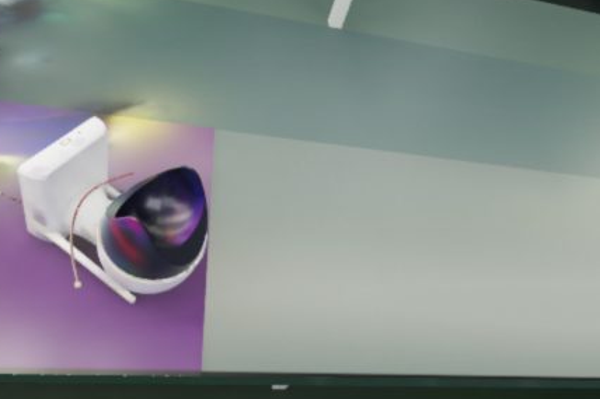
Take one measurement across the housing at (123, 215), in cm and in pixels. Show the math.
True span ≈ 19.2 cm
Edges: (59, 138), (180, 282)
Span in pixels = √((180 - 59)² + (282 - 138)²) = 188 px
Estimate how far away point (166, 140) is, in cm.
65.2
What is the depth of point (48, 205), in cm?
44.3
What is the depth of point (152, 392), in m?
1.100
